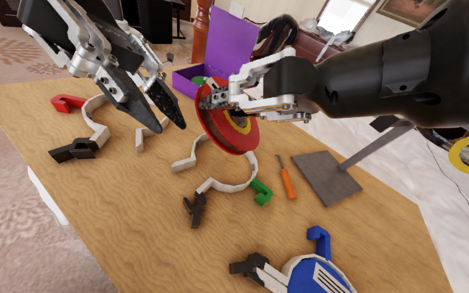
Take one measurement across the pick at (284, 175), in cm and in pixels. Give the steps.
Physical size ≈ 12.5 cm
Edges: (278, 155), (293, 200)
Size in pixels = √((293 - 278)² + (200 - 155)²) = 47 px
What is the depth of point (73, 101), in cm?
30.3
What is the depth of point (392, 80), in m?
0.08
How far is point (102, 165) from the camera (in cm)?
25.5
